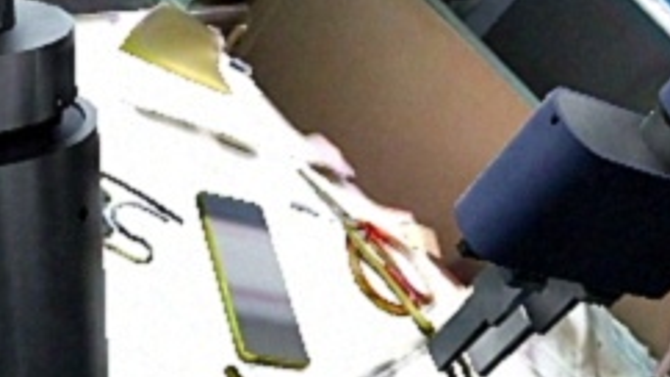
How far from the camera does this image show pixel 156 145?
1.16 meters

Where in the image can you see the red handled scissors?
(375,242)

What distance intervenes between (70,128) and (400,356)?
0.81m

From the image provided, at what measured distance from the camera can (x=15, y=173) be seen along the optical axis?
0.32 metres

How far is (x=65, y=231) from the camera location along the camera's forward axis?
0.34m

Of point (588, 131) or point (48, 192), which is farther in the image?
point (588, 131)

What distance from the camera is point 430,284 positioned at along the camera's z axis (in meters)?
1.24

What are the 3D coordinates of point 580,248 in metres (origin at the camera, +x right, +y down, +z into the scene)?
(0.123, 0.030, 0.655)

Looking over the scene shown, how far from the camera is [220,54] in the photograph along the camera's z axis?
4.249 feet

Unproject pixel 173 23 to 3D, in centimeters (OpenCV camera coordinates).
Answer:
(-15.2, -15.5, 124.5)

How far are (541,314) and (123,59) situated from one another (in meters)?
0.61

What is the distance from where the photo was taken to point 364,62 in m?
1.49

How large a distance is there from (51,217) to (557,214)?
1.124 ft

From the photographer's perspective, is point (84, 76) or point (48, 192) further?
point (84, 76)

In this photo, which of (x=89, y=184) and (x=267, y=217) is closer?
(x=89, y=184)

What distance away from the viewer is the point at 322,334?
1.11 metres

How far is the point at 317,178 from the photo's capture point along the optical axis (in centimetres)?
126.7

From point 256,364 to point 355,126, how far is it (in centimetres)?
53.7
